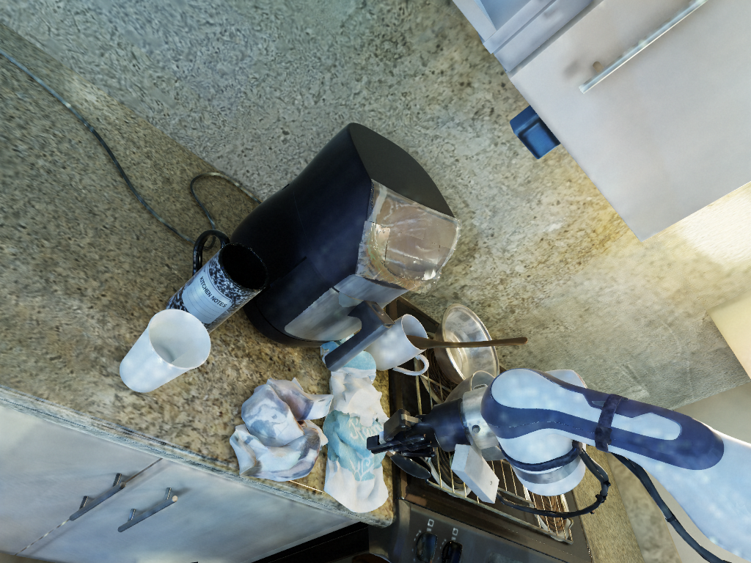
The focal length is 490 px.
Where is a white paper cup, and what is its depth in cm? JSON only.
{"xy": [164, 347], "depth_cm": 71.3}
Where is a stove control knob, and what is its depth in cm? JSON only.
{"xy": [425, 545], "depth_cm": 93.0}
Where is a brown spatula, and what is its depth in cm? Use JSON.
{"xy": [425, 341], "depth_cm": 107.9}
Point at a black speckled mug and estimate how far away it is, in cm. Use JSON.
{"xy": [209, 288], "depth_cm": 71.7}
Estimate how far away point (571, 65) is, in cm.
62.0
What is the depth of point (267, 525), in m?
0.995
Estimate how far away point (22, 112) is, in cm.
78.1
